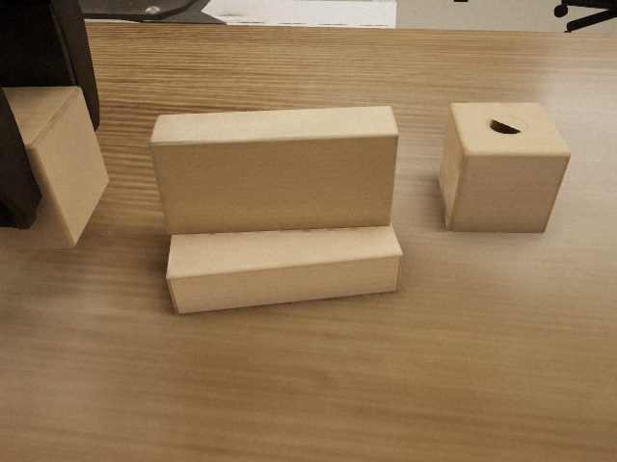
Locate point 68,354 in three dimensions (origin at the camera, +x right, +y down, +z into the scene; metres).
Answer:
(-0.060, 0.031, 0.131)

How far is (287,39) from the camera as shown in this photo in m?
0.296

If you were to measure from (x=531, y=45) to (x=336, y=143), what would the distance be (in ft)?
0.675

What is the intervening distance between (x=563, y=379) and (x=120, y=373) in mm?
104

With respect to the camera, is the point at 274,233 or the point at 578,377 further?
the point at 274,233

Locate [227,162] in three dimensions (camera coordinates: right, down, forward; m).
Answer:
(-0.020, -0.017, 0.129)

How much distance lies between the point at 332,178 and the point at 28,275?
0.094 metres

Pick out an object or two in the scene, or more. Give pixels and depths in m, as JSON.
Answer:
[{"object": "wooden cube", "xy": [517, 160], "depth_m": 0.145}, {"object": "flat wooden block", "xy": [231, 283], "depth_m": 0.135}, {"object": "rectangular wooden block", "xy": [209, 194], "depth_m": 0.135}]

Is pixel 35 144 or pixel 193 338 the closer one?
pixel 35 144

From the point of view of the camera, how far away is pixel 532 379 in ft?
0.400

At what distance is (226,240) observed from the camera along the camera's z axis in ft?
0.464

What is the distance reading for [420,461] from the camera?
108 mm

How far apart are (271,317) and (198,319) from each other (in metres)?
0.019

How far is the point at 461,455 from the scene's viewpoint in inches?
4.27

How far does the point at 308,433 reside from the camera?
11.3 cm

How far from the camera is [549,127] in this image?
15.4 cm

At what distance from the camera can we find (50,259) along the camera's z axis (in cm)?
15.9

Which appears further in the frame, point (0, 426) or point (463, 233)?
point (463, 233)
